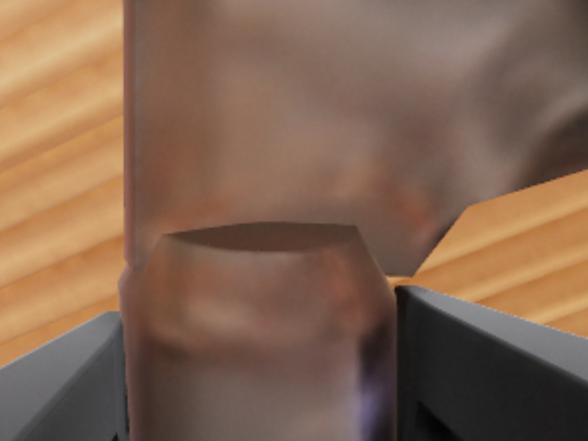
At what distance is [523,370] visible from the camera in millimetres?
63

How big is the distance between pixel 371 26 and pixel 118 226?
0.06m

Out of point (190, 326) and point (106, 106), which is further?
point (106, 106)

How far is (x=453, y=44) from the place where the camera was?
0.08m

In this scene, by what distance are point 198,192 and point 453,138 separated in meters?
0.02

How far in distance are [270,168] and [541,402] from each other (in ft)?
0.11

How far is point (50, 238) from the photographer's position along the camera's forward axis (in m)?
0.13

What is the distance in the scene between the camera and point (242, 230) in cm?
8.4

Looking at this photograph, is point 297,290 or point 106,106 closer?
point 297,290

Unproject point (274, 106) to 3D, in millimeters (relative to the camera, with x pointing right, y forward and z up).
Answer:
(-2, 80, 10)

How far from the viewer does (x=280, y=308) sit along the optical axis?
81 millimetres

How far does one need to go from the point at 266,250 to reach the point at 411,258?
0.02m

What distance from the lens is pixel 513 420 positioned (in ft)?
0.21

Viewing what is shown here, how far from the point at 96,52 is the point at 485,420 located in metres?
0.07

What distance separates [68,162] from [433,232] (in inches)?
2.09

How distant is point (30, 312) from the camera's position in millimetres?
132

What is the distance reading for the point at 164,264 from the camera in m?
0.08

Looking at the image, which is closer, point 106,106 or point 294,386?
point 294,386

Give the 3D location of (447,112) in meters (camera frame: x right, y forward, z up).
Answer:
(0.013, 0.082, 0.009)

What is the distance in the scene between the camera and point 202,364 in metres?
0.09

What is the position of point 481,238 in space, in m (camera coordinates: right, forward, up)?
(0.026, 0.132, -0.002)
